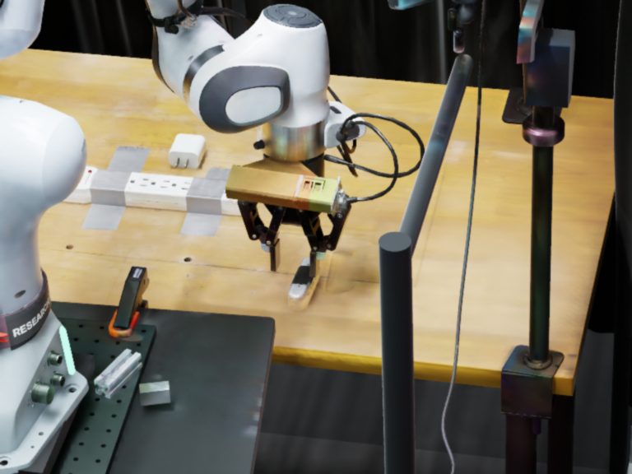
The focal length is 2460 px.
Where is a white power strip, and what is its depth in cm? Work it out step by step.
Location: (138, 189)
Endpoints: (125, 188), (185, 194)
Span in the image = sqrt((185 - 125)^2 + (194 - 188)^2) = 60 px
True span ≈ 8.2 cm
Distance from the camera = focal length * true span / span in the image = 2460 * 8.2 / 60 = 336.2 cm
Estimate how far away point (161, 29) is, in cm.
291.5
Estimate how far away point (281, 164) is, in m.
2.939
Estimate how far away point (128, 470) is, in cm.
273.9
